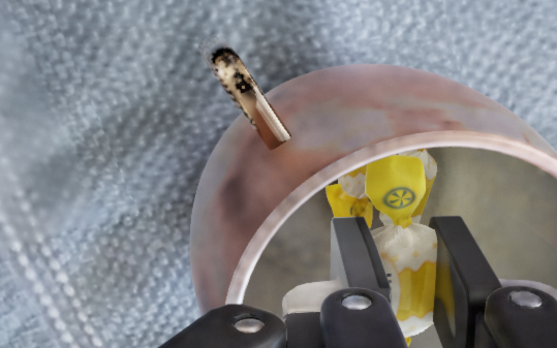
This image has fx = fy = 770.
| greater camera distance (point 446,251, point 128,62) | point 128,62 |
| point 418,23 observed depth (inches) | 9.4 |
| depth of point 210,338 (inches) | 4.6 |
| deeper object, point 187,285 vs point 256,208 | point 187,285 |
